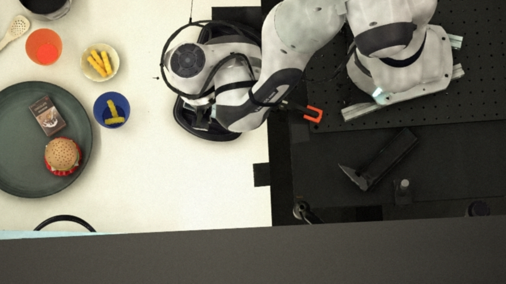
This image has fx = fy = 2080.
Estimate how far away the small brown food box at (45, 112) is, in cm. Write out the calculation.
True span: about 7.6 cm
Opposite edges: (38, 101), (57, 131)
Span in pixels = sqrt((57 - 38)^2 + (131 - 101)^2) = 36 px
Distance = focal length * true span / span in pixels = 2080 * 7.6 / 36 = 439.1 cm
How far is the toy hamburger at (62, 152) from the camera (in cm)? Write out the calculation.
True span: about 8.3 cm
Opposite edges: (62, 136), (62, 175)
Span in pixels = 175 - 136 = 39 px
Distance = focal length * true span / span in pixels = 2080 * 8.3 / 39 = 442.7 cm
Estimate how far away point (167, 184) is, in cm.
440.5
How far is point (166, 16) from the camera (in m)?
4.467
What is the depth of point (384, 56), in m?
3.712
